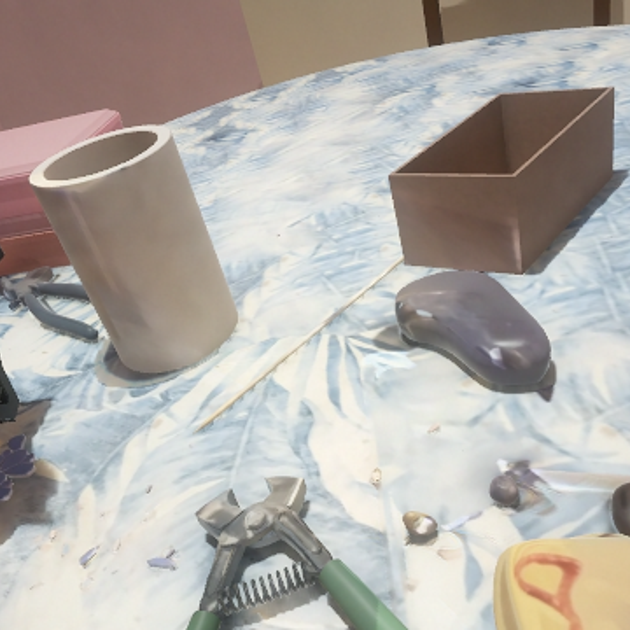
> Does the beige cylinder pot at (126,198) have a width larger than 9 inches?
No.
> What's the depth of the beige cylinder pot at (126,198) in this frame?
16.6 inches.
> Length of the beige cylinder pot at (126,198) (longest side)?
7.2 inches.
